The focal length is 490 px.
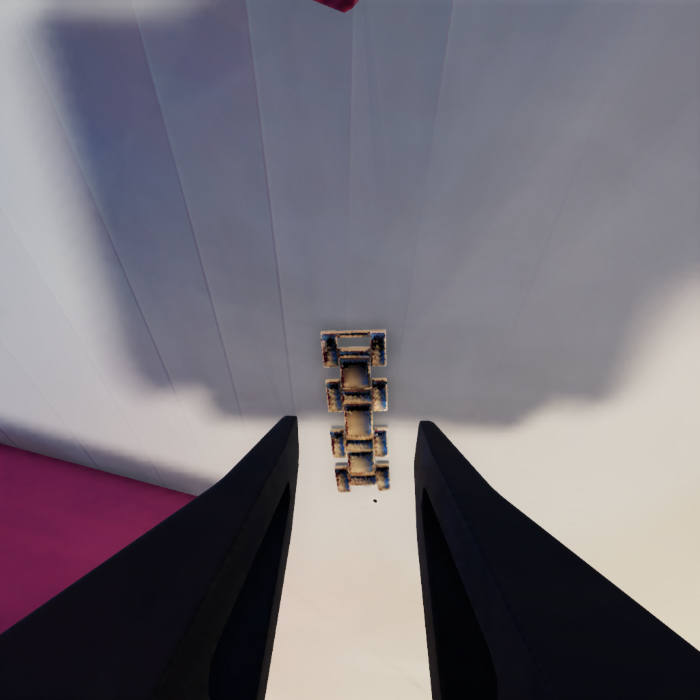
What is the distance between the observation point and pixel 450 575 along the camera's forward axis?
0.309ft

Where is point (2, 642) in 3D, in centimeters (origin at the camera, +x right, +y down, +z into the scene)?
(-3.2, 2.7, 4.5)

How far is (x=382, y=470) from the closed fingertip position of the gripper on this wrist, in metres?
0.034

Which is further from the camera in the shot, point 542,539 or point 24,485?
point 24,485

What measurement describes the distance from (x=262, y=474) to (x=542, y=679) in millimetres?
49

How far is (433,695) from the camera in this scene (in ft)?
0.293

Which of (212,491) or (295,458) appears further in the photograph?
(295,458)

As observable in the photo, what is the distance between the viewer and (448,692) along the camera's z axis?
83 mm

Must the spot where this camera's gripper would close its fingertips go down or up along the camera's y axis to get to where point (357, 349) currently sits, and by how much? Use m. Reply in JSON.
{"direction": "up", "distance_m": 0.021}

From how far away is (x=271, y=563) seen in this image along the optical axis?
9.5cm

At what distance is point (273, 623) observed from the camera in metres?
0.093

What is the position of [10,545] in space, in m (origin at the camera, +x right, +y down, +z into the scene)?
(-0.086, 0.050, 0.125)

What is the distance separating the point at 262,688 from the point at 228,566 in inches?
1.67

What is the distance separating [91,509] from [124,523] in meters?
0.010

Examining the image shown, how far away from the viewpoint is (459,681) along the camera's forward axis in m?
0.084

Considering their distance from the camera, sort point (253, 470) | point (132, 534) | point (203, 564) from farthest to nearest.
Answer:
point (132, 534), point (253, 470), point (203, 564)

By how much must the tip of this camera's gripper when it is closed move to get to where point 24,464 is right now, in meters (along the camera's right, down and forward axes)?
(-0.097, 0.013, 0.029)

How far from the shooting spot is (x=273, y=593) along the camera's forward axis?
9.2cm

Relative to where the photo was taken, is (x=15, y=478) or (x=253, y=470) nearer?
(x=253, y=470)

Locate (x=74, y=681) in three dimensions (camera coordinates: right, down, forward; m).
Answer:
(-0.023, 0.028, 0.042)

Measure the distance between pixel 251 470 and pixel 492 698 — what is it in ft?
0.184

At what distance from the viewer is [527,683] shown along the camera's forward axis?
1.85 inches

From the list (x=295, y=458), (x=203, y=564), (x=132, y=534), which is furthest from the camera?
(x=132, y=534)

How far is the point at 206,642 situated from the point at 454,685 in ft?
0.169

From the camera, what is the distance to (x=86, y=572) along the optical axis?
0.126 metres

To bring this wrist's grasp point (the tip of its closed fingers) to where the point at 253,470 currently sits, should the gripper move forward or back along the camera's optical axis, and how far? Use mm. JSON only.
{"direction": "back", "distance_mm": 33}

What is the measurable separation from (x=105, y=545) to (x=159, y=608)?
0.100 m
